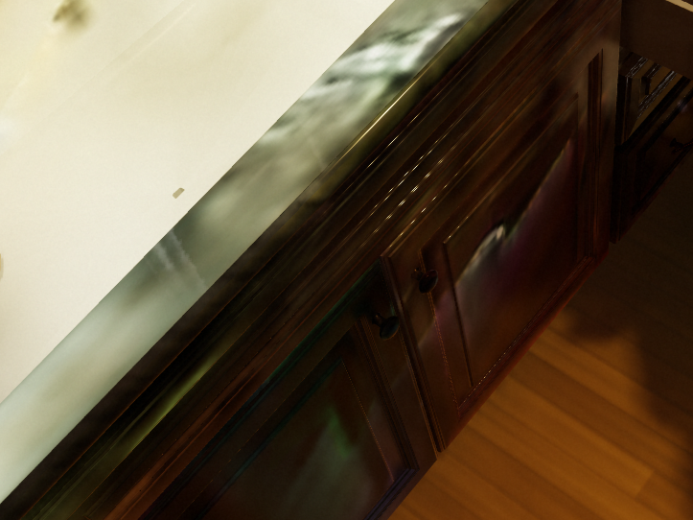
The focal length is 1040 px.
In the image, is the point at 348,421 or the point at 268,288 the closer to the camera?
the point at 268,288

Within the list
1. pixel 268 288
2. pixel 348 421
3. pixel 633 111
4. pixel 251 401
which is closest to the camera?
pixel 268 288

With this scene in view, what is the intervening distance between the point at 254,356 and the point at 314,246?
129 mm

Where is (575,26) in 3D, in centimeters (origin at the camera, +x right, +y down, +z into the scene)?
(25.7, -26.2, 116.6)

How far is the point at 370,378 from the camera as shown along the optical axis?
49.67 inches

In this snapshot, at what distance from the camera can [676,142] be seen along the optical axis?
5.415 ft

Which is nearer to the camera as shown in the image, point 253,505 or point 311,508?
point 253,505

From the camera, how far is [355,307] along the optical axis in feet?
3.62

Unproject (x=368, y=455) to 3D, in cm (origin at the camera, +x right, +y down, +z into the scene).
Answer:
(2.9, 25.5, 135.9)

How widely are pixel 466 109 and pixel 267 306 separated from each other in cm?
29.9

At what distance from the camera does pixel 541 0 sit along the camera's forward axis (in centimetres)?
106.7

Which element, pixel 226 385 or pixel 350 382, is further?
pixel 350 382

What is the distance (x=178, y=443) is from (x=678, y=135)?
3.404 feet

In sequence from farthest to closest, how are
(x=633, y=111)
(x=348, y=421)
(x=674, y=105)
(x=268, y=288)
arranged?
(x=674, y=105) > (x=633, y=111) > (x=348, y=421) > (x=268, y=288)

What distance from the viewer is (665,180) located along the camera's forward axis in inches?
68.46

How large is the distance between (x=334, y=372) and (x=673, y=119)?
765 millimetres

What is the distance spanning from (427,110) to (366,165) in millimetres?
86

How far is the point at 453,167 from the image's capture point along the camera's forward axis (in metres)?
1.11

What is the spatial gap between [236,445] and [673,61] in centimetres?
73.9

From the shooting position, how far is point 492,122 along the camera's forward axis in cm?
112.6

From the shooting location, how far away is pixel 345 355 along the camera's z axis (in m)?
1.17

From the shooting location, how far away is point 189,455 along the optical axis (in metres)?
1.00

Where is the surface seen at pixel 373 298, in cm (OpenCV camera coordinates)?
(2.9, 4.2, 112.7)
